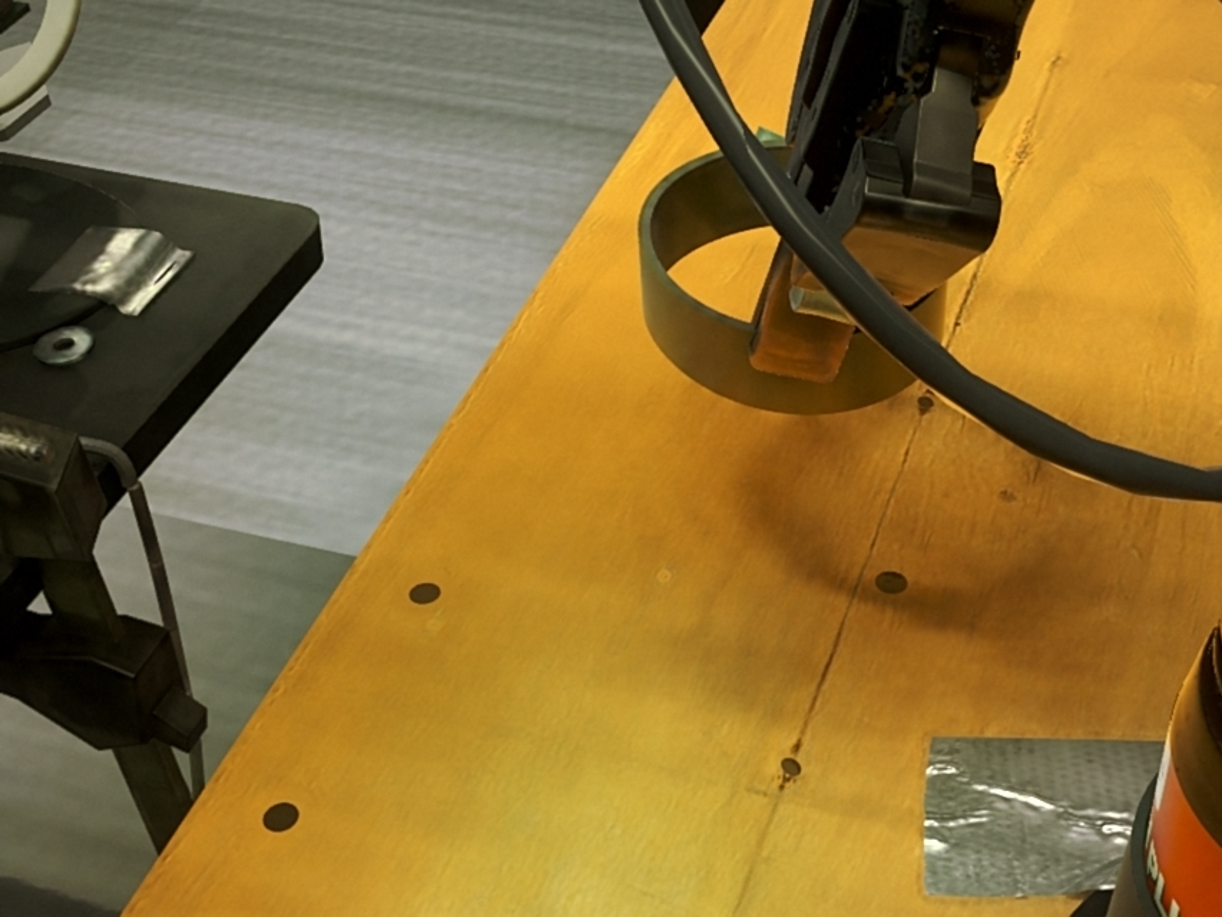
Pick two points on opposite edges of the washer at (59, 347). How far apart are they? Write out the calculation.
Actual span ≈ 2.1 cm
Edges: (34, 356), (94, 336)
Apparent span = √((94 − 34)² + (356 − 336)²) = 63 px
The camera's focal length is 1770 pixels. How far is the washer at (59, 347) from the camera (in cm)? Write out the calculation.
Depth = focal length × actual span ÷ apparent span = 1770 × 2.1 ÷ 63 = 59.0 cm
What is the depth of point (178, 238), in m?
0.660
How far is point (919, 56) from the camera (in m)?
0.331
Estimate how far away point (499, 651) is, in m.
0.481
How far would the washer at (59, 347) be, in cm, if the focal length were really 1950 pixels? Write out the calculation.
Depth = focal length × actual span ÷ apparent span = 1950 × 2.1 ÷ 63 = 65.0 cm
